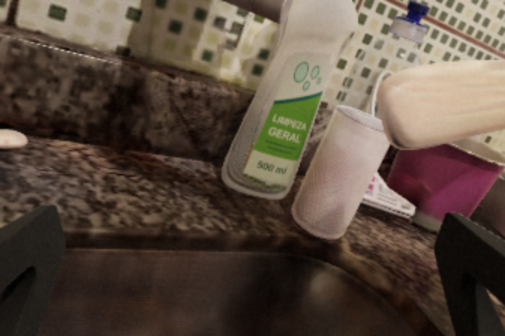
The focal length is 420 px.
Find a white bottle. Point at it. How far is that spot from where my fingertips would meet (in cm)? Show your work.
Where the fingertips would meet: pixel (254, 227), depth ≈ 11.0 cm
White bottle: pixel (328, 21), depth ≈ 35.9 cm
Ahead = object depth − fingertip depth = 35.9 − 11.0 = 24.9 cm
Right of the fingertips ≈ 5.6 cm
Down from the fingertips ≈ -11.3 cm
Total distance = √(ahead² + right² + down²) = √(24.9² + 5.6² + (-11.3)²) = 27.9 cm
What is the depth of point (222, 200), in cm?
37.8
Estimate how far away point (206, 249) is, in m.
0.329
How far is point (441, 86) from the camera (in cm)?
13.8
